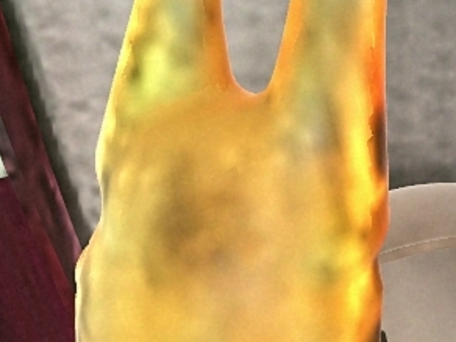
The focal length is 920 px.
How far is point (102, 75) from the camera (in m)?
0.231
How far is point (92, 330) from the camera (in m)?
0.115
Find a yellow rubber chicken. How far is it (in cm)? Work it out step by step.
Pixel: (275, 244)
Edge pixels: (101, 203), (388, 203)
Span in the image = 388 − 101 = 287 px
Real span ≈ 3.6 cm
Distance = focal length × real span ÷ span in the image = 920 × 3.6 ÷ 287 = 11.5 cm
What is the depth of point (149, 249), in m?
0.109
